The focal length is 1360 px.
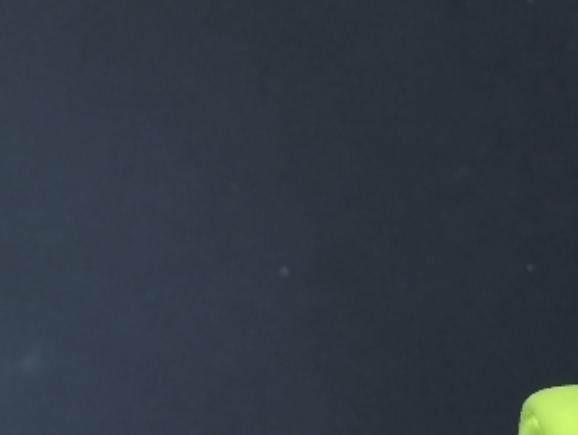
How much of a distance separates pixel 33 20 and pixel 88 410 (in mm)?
123

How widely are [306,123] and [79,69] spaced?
70mm

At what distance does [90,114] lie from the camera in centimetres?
40.8

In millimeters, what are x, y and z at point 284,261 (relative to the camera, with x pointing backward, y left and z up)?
(-387, 1, -12)

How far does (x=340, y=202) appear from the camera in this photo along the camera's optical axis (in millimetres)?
392

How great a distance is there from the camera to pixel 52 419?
1.229 feet

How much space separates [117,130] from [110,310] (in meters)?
0.06

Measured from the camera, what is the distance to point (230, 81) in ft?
1.34

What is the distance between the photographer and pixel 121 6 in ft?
1.38

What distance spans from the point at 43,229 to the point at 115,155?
0.097ft

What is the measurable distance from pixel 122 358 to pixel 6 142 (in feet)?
0.25

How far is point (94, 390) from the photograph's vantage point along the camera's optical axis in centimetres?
37.7

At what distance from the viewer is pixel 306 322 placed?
1.246 feet

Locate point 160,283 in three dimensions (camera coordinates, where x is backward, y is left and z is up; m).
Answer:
(-0.387, 0.036, -0.018)

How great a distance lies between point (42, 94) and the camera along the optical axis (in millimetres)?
411

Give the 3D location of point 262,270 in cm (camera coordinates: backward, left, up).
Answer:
(-38.6, 0.7, -1.5)

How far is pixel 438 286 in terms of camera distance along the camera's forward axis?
381 mm

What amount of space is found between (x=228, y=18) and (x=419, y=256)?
3.77 inches
